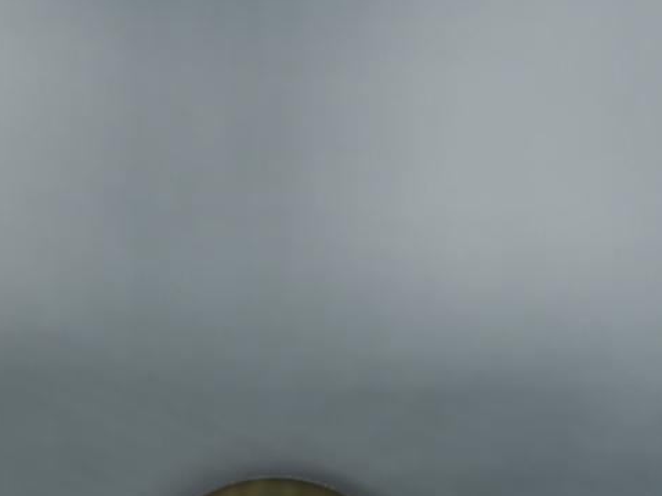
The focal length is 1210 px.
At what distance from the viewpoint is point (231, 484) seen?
0.108 meters

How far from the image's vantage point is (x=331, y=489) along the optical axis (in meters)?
0.108

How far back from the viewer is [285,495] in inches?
4.20

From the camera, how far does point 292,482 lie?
0.107 metres

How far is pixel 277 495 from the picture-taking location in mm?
107

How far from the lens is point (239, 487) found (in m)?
0.107
